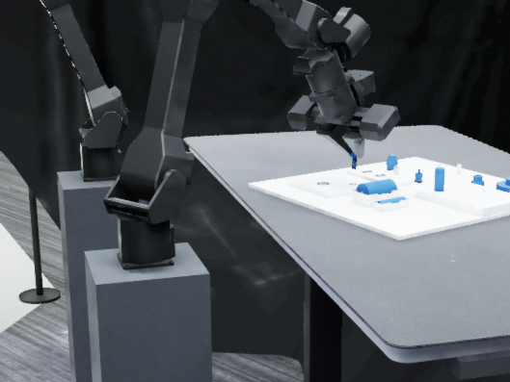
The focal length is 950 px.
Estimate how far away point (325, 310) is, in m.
2.22
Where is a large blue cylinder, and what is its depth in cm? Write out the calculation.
Location: (367, 187)
Edges: (356, 191), (396, 184)
Size in pixels = √((396 − 356)² + (191 − 184)²) = 41 px
Real size ≈ 6.4 cm
Depth = focal length × real size ÷ size in pixels = 950 × 6.4 ÷ 41 = 148.3 cm
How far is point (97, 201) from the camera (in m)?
1.63
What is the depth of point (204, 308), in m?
1.20
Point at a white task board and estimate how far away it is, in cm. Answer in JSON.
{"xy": [469, 196], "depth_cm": 148.3}
